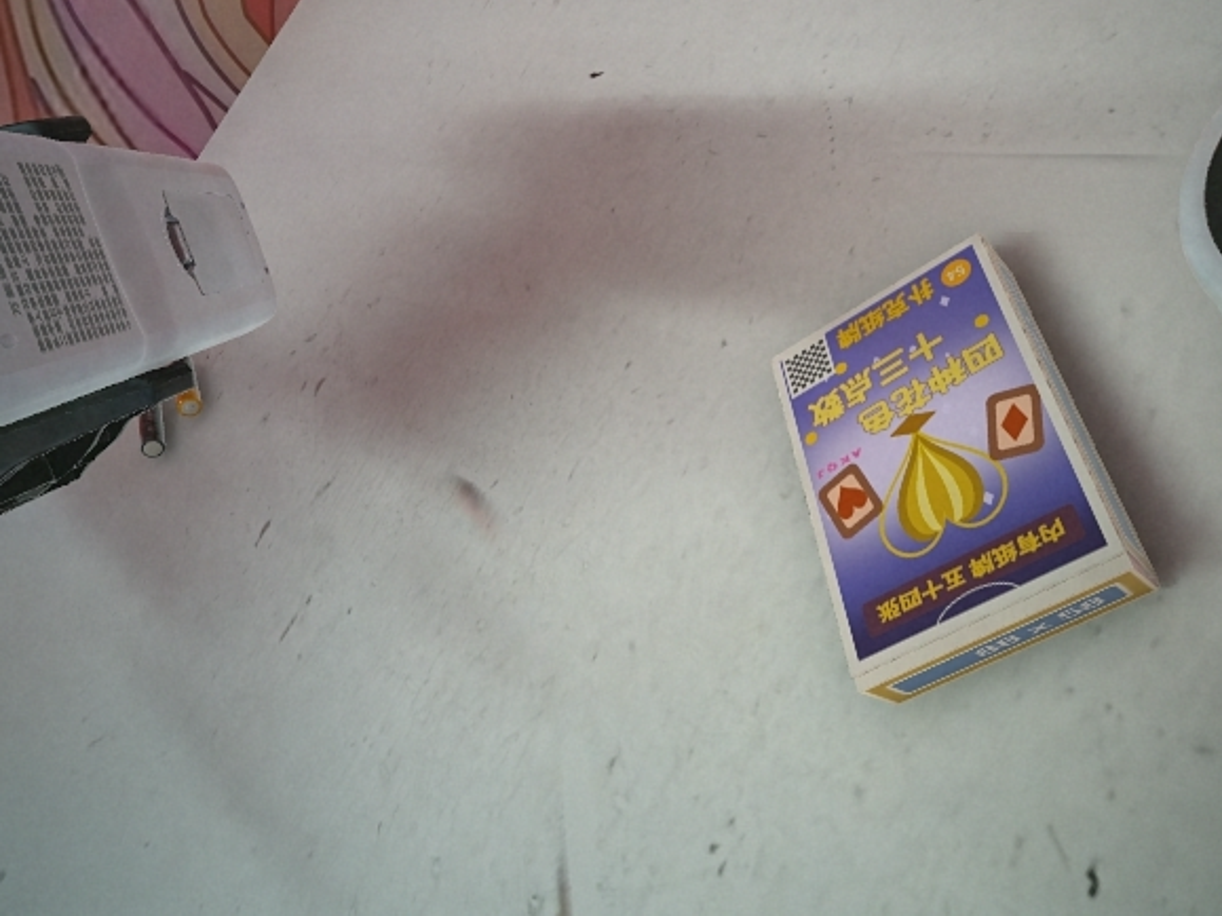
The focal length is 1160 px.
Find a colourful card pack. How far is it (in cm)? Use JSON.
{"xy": [944, 450], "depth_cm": 23.6}
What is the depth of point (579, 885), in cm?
26.6
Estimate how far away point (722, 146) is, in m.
0.368
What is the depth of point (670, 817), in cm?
25.9
